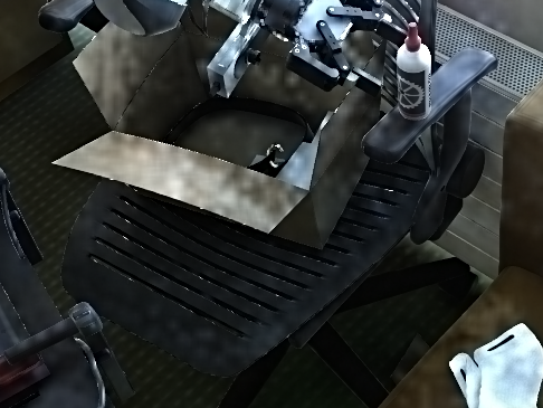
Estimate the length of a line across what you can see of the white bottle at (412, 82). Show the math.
Actual size ≈ 3.8 cm
Edges: (397, 82), (430, 82)
Apparent size = 430 − 397 = 33 px
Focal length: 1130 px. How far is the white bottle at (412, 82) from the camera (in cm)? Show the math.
Distance from the camera = focal length × actual size ÷ apparent size = 1130 × 3.8 ÷ 33 = 130.1 cm
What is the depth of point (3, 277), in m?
1.192
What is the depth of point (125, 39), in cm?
158.2
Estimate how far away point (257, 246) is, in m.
1.594
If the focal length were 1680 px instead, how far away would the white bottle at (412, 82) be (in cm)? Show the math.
Distance from the camera = focal length × actual size ÷ apparent size = 1680 × 3.8 ÷ 33 = 193.5 cm
